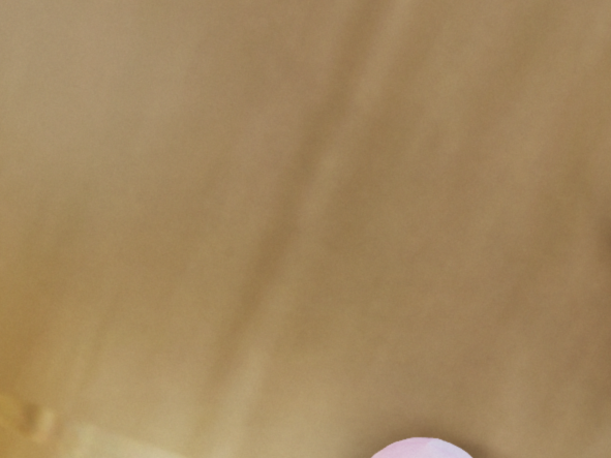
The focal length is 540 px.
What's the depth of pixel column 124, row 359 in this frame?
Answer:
13.2 cm
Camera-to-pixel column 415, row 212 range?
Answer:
12.3 cm
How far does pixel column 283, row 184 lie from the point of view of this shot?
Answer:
12.9 cm
